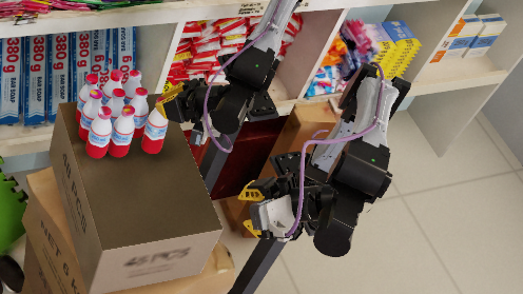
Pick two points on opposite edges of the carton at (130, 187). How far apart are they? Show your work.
Actual span ≈ 32.3 cm
Edge pixels: (63, 206), (199, 169)
Span in pixels = √((199 - 63)² + (206 - 169)²) = 141 px
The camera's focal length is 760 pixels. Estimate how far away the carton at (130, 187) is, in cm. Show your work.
Distance = focal length × actual span / span in pixels = 760 × 32.3 / 141 = 174.1 cm
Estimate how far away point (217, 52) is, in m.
2.414
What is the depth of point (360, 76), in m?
1.349
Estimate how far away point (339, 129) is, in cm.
146.9
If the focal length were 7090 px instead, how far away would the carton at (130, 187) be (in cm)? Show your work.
Distance = focal length × actual span / span in pixels = 7090 × 32.3 / 141 = 1624.2 cm
